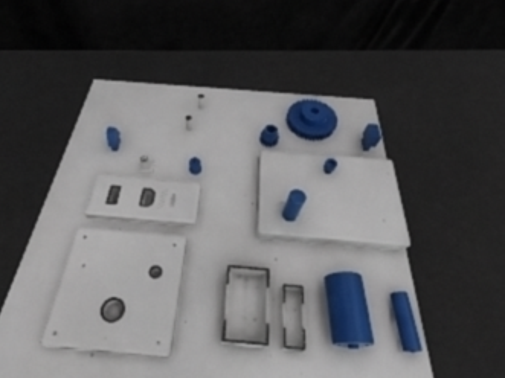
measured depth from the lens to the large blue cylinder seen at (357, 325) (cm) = 26.7
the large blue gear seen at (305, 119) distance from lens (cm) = 40.0
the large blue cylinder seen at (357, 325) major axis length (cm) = 6.3
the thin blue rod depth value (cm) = 28.4
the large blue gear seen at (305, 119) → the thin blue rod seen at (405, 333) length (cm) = 24.9
